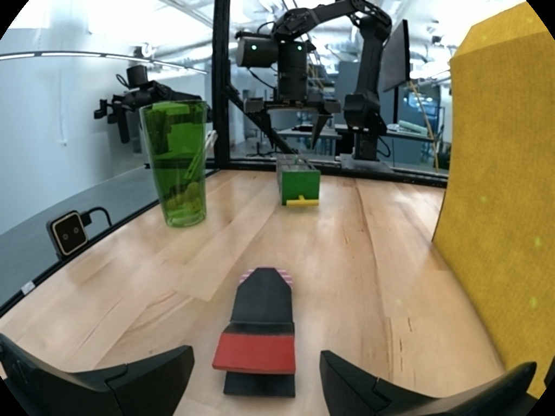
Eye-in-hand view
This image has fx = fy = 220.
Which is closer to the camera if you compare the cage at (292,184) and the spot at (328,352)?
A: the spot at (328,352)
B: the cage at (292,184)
A
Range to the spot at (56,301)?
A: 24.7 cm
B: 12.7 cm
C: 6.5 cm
B
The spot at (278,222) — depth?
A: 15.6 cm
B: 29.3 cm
B
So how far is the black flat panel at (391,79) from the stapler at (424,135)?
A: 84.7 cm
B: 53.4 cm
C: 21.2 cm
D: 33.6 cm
B
